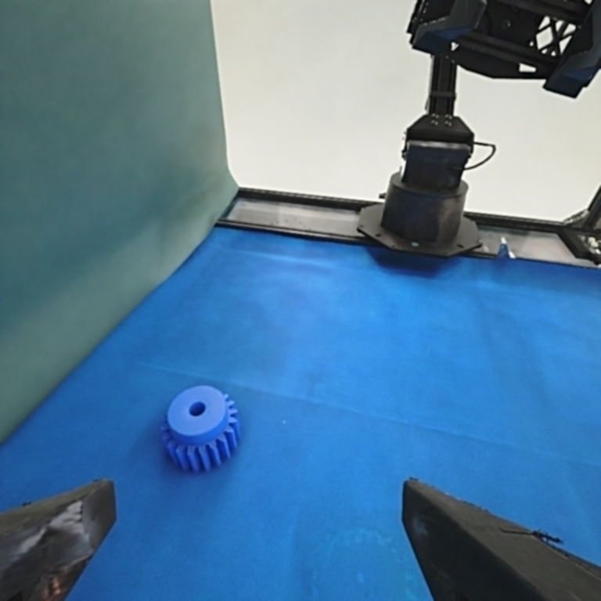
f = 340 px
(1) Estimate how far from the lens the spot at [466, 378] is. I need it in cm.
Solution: 38.1
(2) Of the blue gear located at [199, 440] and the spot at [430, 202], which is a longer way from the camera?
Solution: spot at [430, 202]
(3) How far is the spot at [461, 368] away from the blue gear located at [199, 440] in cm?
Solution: 29.4
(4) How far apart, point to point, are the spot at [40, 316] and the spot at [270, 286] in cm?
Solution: 28.0
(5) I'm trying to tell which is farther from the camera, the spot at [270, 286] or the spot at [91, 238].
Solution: spot at [270, 286]
